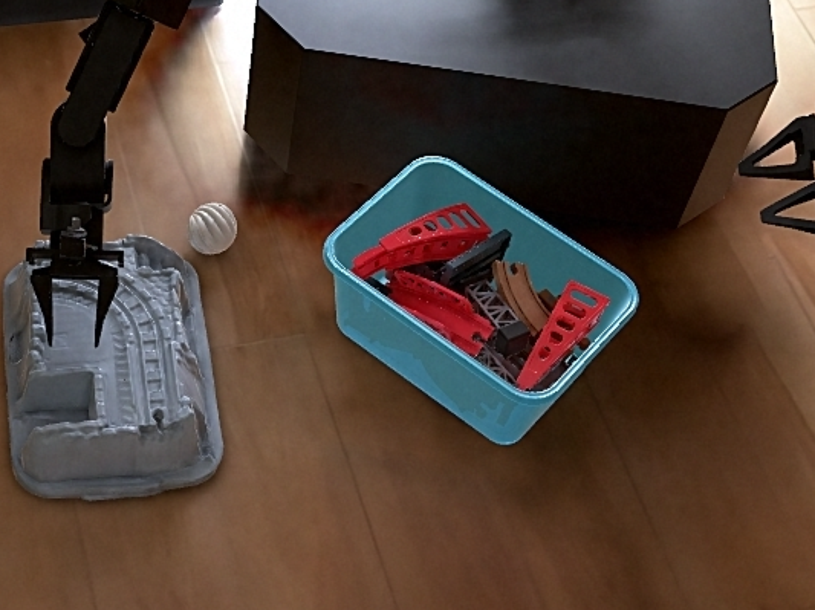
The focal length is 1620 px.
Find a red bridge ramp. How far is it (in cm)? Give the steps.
Pixel: (590, 315)
Endpoints: (543, 375), (590, 289)
Apparent span = sqrt((590 - 543)^2 + (375 - 289)^2) = 98 px
Real span: about 11.0 cm
Depth = focal length * real span / apparent span = 1620 * 11.0 / 98 = 181.8 cm
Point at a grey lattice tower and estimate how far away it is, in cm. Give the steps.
Pixel: (517, 329)
Endpoints: (470, 277), (518, 351)
Apparent span = sqrt((518 - 470)^2 + (351 - 277)^2) = 88 px
Real span: about 10.2 cm
Depth = focal length * real span / apparent span = 1620 * 10.2 / 88 = 187.8 cm
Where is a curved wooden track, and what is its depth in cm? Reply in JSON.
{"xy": [529, 311], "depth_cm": 183.5}
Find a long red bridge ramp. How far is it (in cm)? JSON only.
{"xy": [369, 260], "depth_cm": 181.4}
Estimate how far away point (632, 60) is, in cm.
185.5
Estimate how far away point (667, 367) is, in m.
1.911
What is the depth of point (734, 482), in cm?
182.3
